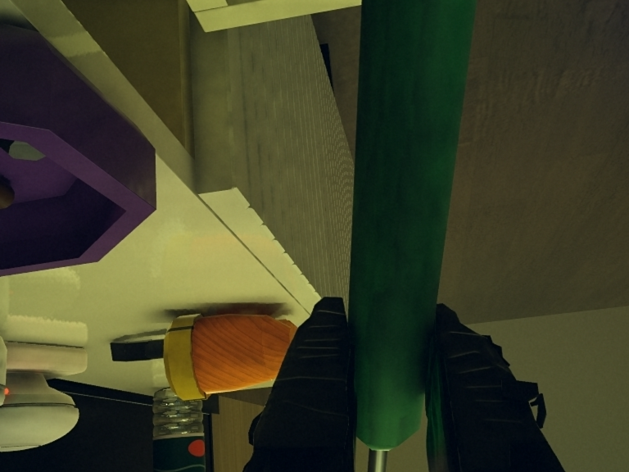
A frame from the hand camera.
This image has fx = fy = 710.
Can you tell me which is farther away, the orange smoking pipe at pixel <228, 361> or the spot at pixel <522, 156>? The spot at pixel <522, 156>
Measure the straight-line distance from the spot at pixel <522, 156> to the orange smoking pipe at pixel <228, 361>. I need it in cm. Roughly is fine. 108 centimetres
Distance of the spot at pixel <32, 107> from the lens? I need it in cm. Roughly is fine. 16 centimetres
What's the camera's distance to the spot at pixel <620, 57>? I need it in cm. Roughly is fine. 107 centimetres
